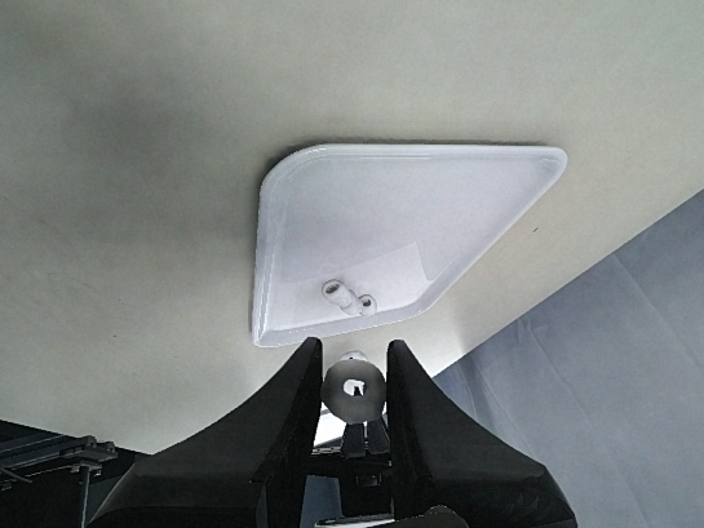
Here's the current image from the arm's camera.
Operator: checking depth order, pixel (429, 221) or pixel (603, 9) nearer the camera? Answer in a sentence.
Robot: Comparing how far pixel (429, 221) and pixel (603, 9) are from the camera, the nearer is pixel (603, 9).
Operator: So how far away from us is the white tray located at (410, 195) in this picture? Report lengths in centimetres. Answer in a sentence.
Robot: The white tray located at (410, 195) is at a depth of 22 cm.
Operator: Under 5 cm from the camera, the hollow cylinder located at (375, 402)? (Y/N)
Robot: N
Operator: Is pixel (327, 311) located more distant from the camera compared to pixel (165, 230)? (Y/N)
Robot: Y
Operator: How far off is pixel (327, 311) from pixel (615, 239)? Report lengths in centimetres. Answer in a sentence.
Robot: The vector from pixel (615, 239) to pixel (327, 311) has a length of 36 cm.
